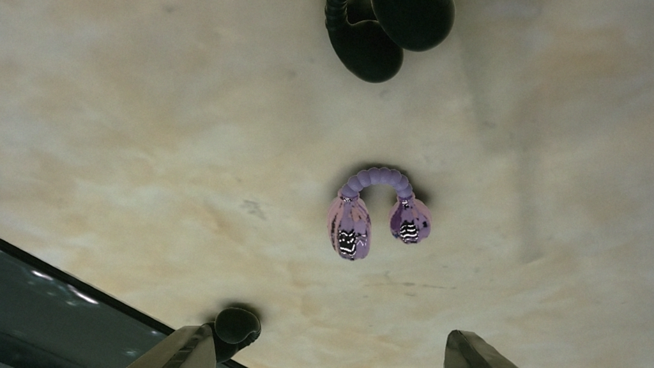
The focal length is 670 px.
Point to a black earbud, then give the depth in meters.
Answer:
[424, 22], 0.124 meters

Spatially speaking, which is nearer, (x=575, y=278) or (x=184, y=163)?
(x=184, y=163)

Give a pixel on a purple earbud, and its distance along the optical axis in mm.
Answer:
(356,223), 182 mm

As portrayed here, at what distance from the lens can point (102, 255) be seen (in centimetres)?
22.4

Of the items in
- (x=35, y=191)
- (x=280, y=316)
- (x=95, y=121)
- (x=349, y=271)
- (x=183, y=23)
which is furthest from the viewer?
(x=280, y=316)

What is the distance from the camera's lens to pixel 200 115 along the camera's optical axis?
0.168m

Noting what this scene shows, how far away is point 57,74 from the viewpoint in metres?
0.157

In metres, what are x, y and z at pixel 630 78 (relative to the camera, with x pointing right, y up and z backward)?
(0.071, 0.025, -0.157)

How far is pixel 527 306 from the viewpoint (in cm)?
25.1

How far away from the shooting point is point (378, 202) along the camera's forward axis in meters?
0.198

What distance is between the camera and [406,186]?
185 mm

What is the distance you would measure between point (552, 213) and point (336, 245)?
0.067m

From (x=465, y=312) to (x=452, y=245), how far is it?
51 millimetres

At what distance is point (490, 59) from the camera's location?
15.2 centimetres

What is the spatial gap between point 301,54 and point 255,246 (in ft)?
0.278

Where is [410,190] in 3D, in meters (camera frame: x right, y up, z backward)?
(0.023, -0.002, -0.186)

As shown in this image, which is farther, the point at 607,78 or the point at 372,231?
the point at 372,231

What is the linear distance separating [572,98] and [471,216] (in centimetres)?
5.3

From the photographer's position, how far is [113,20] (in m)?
0.144
